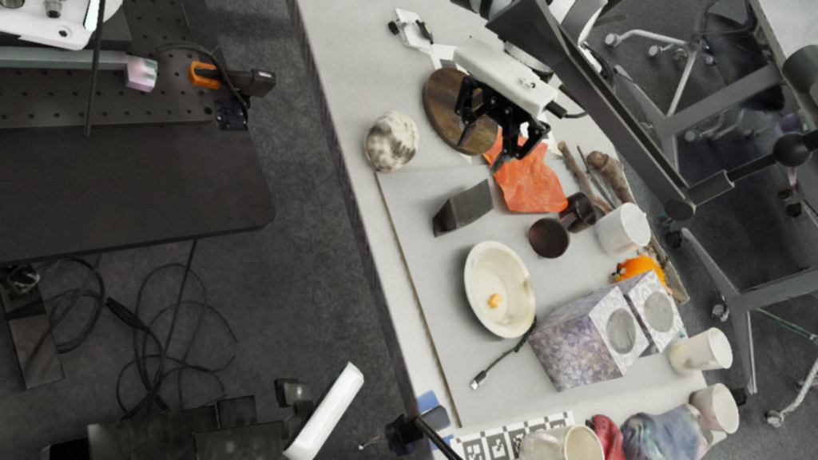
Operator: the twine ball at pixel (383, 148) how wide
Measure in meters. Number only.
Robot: 0.09
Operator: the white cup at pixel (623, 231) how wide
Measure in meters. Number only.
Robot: 0.11
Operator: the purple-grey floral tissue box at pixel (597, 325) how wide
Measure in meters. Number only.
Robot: 0.17
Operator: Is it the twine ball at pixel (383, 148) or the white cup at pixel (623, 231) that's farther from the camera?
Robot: white cup
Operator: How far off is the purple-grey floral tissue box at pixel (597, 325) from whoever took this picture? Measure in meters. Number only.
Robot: 1.08
